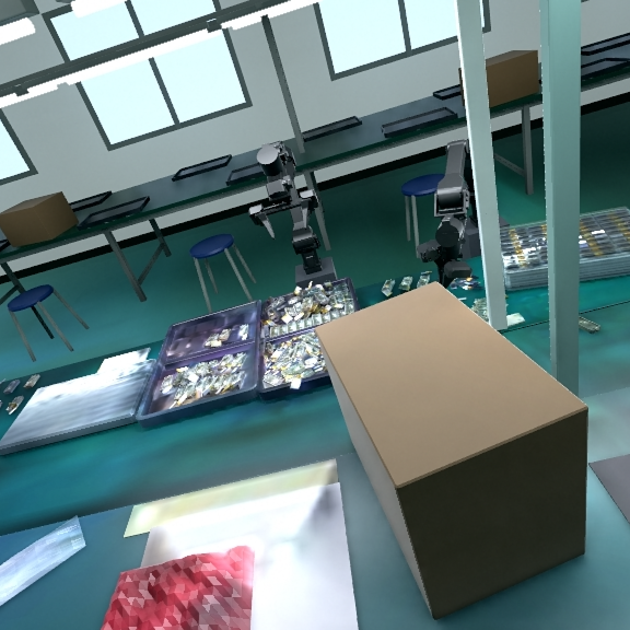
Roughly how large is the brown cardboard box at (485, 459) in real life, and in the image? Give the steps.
True size ≈ 45.6 cm
Edges: (410, 291), (537, 575)
Size in the image = √((537 − 410)² + (575 − 291)²) = 311 px
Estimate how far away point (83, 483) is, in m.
1.09
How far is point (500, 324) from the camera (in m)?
1.13
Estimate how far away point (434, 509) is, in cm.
54.4
